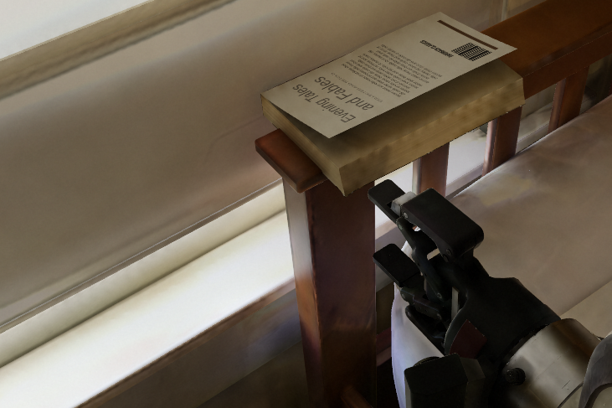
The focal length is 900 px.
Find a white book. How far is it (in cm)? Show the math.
Pixel: (395, 120)
Endpoints: (298, 147), (505, 43)
Apparent size = √((505 - 298)² + (147 - 43)²) = 232 px
True size ≈ 20.2 cm
Distance from the camera = focal length · true size / apparent size = 900 · 20.2 / 232 = 78.4 cm
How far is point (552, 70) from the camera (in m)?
0.906
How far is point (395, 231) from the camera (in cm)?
107.8
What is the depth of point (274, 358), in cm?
110.2
